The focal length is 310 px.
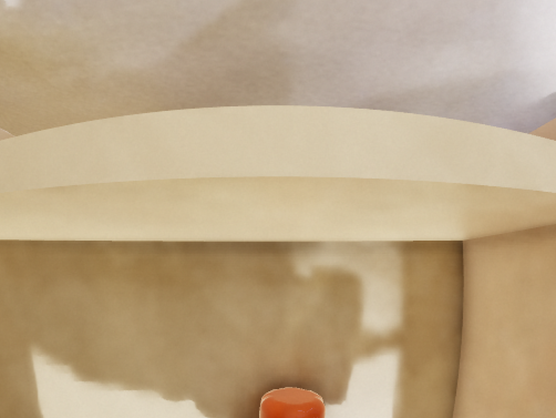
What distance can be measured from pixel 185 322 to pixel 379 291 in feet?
0.315

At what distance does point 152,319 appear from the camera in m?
0.140

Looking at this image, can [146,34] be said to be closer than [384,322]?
No

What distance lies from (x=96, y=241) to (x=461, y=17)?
0.233 m

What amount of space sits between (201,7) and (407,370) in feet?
0.733

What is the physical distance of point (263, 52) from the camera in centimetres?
18.8

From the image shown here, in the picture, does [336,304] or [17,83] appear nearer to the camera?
[336,304]

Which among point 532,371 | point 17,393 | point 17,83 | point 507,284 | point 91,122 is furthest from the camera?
point 17,83

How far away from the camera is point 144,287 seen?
143mm

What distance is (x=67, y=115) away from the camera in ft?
0.862

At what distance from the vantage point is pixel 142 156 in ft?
0.141

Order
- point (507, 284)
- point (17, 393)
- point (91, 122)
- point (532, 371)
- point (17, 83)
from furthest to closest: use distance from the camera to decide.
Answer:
point (17, 83) → point (17, 393) → point (507, 284) → point (532, 371) → point (91, 122)

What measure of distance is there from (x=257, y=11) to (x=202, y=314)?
0.163 meters

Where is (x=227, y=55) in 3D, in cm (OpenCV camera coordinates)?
(-3.4, -10.4, 19.3)

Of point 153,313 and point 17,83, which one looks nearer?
point 153,313

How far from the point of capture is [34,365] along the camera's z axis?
0.436ft

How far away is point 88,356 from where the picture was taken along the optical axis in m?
0.135

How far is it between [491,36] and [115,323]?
266 mm

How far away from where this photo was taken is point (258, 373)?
135 mm

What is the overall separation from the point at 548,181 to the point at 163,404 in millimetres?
177

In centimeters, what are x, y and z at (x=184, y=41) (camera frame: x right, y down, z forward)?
(-6.0, -10.9, 17.6)

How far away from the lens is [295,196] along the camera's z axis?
0.178 ft

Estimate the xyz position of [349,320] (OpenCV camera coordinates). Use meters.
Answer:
(0.034, 0.053, 0.140)
